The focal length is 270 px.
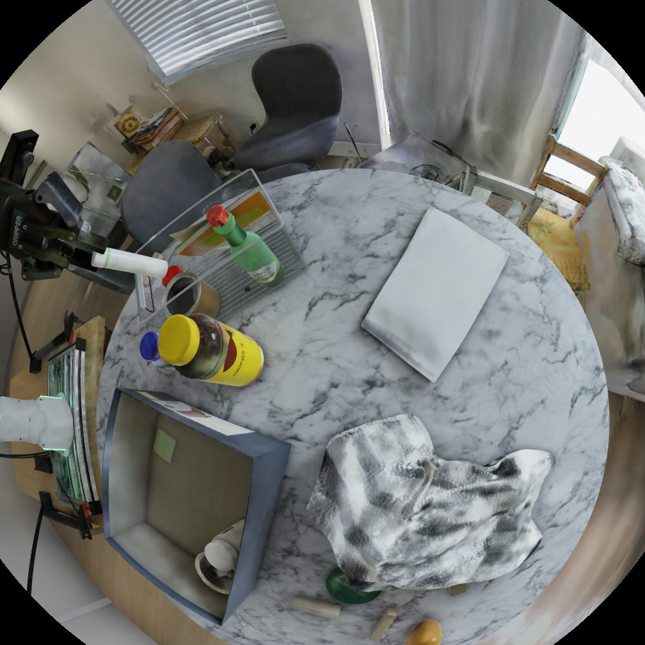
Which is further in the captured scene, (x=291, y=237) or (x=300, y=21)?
(x=300, y=21)

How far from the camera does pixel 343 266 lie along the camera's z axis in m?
0.42

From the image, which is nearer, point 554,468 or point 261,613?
point 554,468

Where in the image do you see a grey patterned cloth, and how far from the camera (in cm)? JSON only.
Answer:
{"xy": [472, 529], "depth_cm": 23.6}

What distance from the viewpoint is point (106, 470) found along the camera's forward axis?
1.008 feet

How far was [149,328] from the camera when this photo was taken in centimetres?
49.2

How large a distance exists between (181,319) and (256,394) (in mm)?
178

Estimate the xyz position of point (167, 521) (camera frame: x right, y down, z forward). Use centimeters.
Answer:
(-29.8, 38.2, 36.5)

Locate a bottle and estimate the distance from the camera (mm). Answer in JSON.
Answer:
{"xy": [231, 355], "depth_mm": 320}

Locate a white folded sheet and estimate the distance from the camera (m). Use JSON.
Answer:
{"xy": [465, 275], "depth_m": 0.362}

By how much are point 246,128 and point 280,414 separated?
180.7 centimetres

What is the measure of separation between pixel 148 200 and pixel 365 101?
1110 mm

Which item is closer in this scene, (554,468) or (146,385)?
(554,468)

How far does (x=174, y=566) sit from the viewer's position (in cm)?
28.7

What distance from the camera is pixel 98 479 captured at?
460 millimetres

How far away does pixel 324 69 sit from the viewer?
0.81 metres

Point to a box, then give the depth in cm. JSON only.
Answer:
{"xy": [157, 534], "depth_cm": 35.4}

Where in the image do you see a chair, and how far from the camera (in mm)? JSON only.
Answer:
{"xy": [304, 79], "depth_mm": 877}

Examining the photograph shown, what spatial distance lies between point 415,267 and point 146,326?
53.1cm

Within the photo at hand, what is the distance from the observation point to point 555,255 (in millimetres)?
805

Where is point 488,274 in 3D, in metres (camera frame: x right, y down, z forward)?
(0.249, -0.072, 0.354)

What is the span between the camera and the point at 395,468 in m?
0.31
